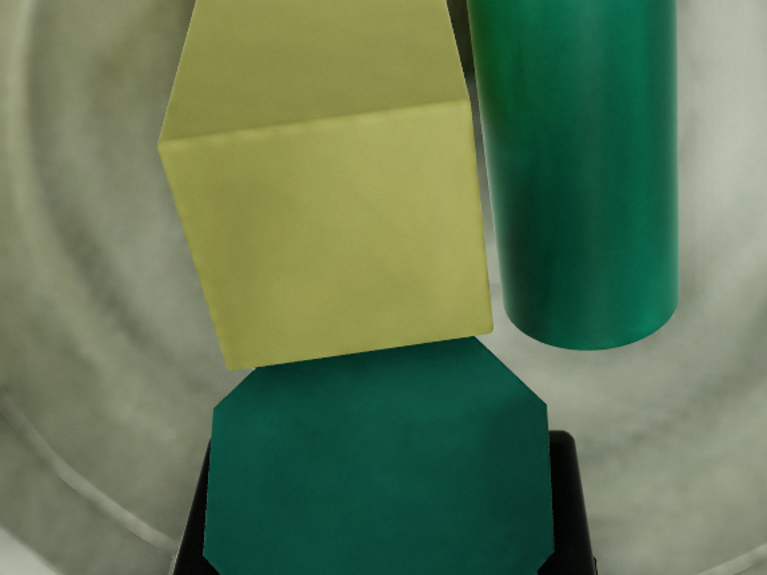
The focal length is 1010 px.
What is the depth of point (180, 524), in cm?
14.9
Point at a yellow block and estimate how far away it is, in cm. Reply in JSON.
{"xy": [290, 50], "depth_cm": 10.6}
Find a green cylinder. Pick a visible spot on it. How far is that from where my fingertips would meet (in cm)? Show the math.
Where the fingertips would meet: pixel (393, 467), depth: about 14.4 cm
Green cylinder: pixel (583, 192), depth: about 13.7 cm
Forward = object depth - fingertip depth = 13.7 - 14.4 = -0.7 cm
Right of the fingertips: about 2.6 cm
Down from the fingertips: about -3.9 cm
Distance = sqrt(forward^2 + right^2 + down^2) = sqrt((-0.7)^2 + 2.6^2 + (-3.9)^2) = 4.7 cm
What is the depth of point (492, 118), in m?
0.139
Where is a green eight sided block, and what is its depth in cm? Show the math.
Pixel: (304, 474)
Opposite edges: (205, 513), (552, 496)
Size in the image = sqrt((552 - 205)^2 + (513 - 496)^2) = 347 px
True size: about 3.7 cm
Depth = focal length * true size / size in the image = 1010 * 3.7 / 347 = 10.8 cm
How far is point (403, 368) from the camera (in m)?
0.114
